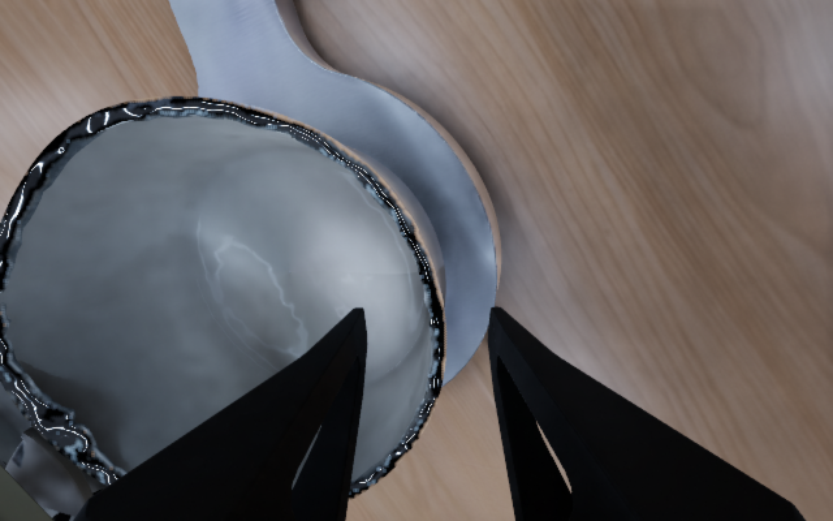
**Question:** Which direction and how far sideways to align the fingertips with the spot at pixel (x=353, y=258) (cm)?
**Answer:** Left by 3.1 centimeters

**Question:** How deep is the spot at pixel (x=68, y=245) relative to the fingertips, in the gripper's pointing direction (cm)?
**Answer:** 0.9 centimeters

**Question:** Which way, and how far, should the hand shift sideways to be centered on the spot at pixel (x=100, y=84) (cm)?
**Answer:** Left by 17.3 centimeters

**Question:** Determine the axial distance between the fingertips and the spot at pixel (x=100, y=84). Answer in cm.
**Answer:** 12.6 centimeters

**Question:** how far forward must the claw go to be level with the spot at pixel (x=353, y=258)
Answer in cm.
**Answer:** 4.5 centimeters

**Question:** The spot at pixel (x=68, y=245), left or right of the fingertips, and how much (cm)?
**Answer:** Left by 11.0 centimeters

